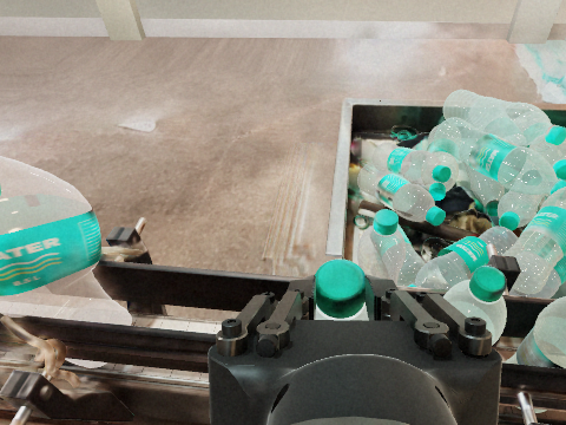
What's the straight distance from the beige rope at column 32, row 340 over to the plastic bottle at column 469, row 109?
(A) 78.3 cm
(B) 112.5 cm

A

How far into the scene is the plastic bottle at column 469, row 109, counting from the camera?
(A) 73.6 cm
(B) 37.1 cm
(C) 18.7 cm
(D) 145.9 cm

A

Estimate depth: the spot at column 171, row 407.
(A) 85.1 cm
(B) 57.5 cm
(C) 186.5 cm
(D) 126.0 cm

B

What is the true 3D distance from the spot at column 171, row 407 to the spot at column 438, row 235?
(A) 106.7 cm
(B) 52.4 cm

B

